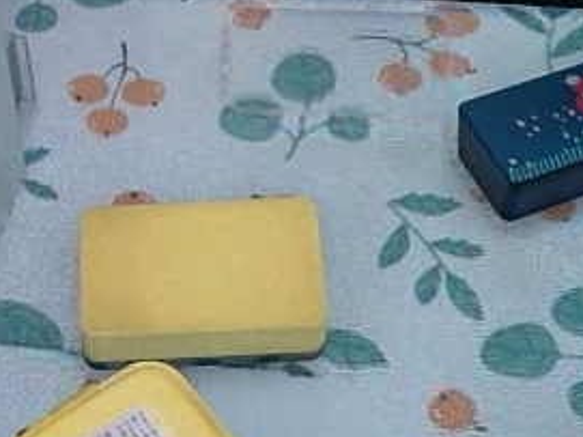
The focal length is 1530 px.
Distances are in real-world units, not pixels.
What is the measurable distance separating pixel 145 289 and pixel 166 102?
140 millimetres

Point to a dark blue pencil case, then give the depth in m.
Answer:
(577, 188), 0.751 m

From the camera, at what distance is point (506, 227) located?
0.750 m

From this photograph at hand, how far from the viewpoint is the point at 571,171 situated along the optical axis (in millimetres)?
733

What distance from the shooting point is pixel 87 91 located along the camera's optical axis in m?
0.792

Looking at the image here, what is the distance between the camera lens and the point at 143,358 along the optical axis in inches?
27.12

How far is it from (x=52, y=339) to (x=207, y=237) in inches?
3.37

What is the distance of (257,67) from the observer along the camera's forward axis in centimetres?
80.5

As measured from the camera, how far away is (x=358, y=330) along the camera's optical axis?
0.712 m

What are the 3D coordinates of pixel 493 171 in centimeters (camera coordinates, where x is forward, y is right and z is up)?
(73.6, 9.6, 2.3)

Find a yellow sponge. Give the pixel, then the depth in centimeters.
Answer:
[153,274], 68.9 centimeters

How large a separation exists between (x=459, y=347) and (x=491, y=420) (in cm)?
3.9

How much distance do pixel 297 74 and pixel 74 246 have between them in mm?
157

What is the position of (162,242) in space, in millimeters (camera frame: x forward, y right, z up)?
(699, -59, -11)

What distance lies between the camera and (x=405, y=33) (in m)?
0.823

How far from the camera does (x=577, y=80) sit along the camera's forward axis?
0.759 metres
